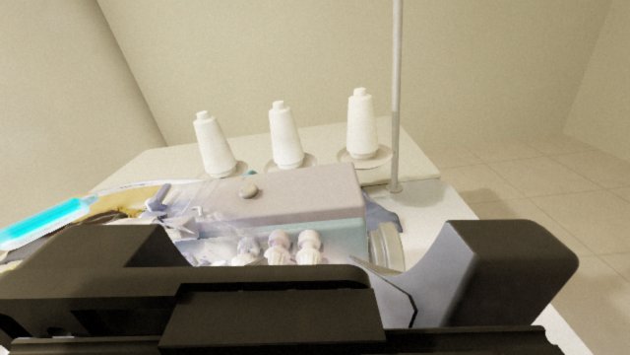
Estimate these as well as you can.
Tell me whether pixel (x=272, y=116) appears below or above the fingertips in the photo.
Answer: above
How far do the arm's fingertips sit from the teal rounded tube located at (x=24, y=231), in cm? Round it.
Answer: 30 cm
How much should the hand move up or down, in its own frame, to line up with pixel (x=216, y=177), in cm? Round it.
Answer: down by 16 cm
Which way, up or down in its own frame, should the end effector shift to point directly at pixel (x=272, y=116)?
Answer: down
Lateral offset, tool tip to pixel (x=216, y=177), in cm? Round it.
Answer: left by 20 cm
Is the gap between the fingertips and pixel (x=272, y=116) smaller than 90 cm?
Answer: yes
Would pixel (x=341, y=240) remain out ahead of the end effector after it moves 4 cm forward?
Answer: yes
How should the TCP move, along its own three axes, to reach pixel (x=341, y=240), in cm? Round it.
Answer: right by 3 cm, down by 6 cm, forward by 8 cm
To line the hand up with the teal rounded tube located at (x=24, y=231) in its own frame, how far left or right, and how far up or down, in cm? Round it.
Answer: left by 28 cm, down by 5 cm
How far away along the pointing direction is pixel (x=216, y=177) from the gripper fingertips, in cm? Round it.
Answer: 36 cm
